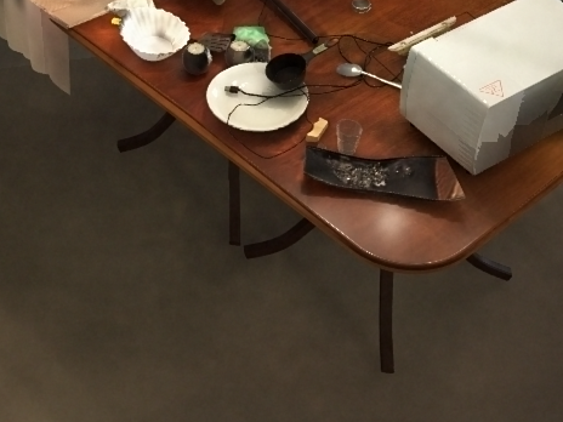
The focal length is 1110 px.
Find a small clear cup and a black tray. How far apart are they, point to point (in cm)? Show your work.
Small clear cup: pixel (351, 130), depth ≈ 229.8 cm
Black tray: pixel (340, 171), depth ≈ 225.3 cm
Difference in the image plane ≈ 9.2 cm
Depth difference = 229.8 - 225.3 = 4.5 cm
Distance = sqrt(difference in the image plane^2 + depth difference^2) = sqrt(9.2^2 + 4.5^2) = 10.2 cm
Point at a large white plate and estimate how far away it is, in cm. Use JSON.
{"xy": [249, 117], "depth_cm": 239.0}
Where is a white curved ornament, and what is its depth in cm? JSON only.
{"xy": [124, 4], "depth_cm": 259.3}
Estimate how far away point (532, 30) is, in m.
2.228
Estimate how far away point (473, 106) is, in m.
2.118
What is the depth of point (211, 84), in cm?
242.5
